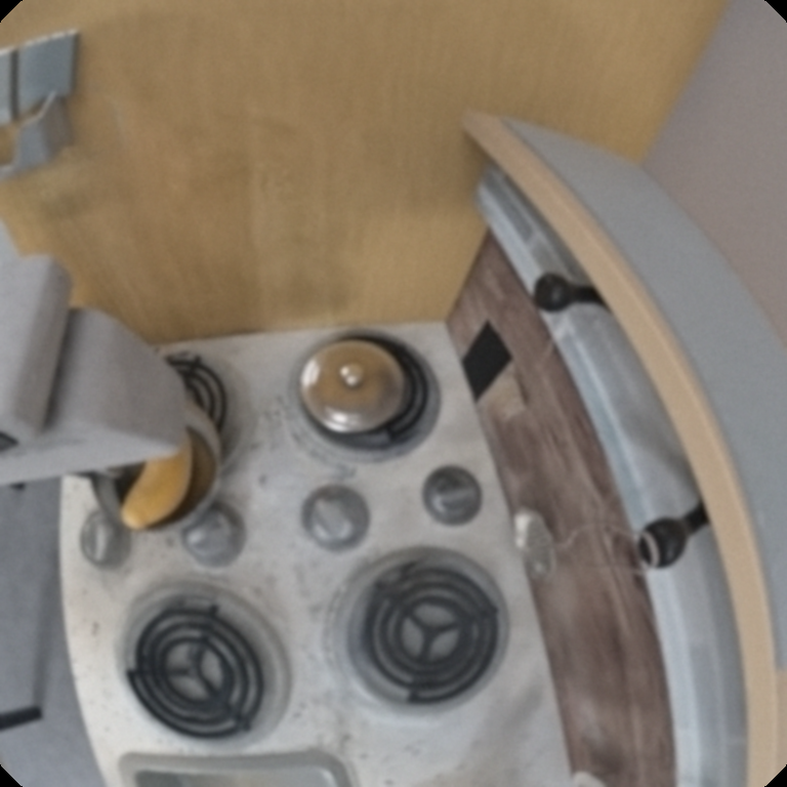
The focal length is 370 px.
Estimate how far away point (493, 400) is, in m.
0.30
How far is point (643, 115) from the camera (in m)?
0.18
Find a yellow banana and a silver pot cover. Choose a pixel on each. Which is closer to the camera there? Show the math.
Yellow banana: pixel (148, 499), depth ≈ 17.5 cm
Silver pot cover: pixel (368, 382), depth ≈ 29.0 cm
Comparison: 17.5 < 29.0
Closer: yellow banana
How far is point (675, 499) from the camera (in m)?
0.12
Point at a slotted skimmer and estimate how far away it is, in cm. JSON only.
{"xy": [531, 545], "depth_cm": 22.1}
